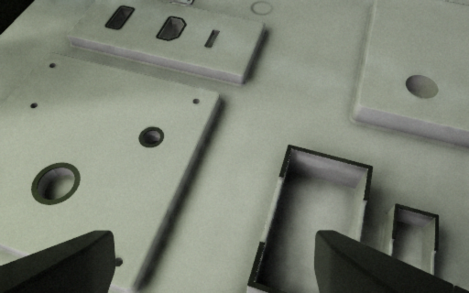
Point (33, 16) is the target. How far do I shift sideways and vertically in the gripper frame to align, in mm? The alignment correction needed for point (33, 16) in gripper coordinates is 134 mm to the left and 79 mm up.
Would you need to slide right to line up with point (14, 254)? No
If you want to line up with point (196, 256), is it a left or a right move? With respect to the fingers, point (196, 256) is located on the left.
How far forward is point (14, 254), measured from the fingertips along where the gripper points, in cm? The approach depth from the fingertips to point (14, 254) is about 6.8 cm.
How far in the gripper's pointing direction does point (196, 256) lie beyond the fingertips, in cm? Looking down the gripper's axis, the fingertips are behind point (196, 256) by 6.7 cm.
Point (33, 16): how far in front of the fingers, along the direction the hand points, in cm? In the gripper's forward direction, the gap from the tips to point (33, 16) measures 18.5 cm.
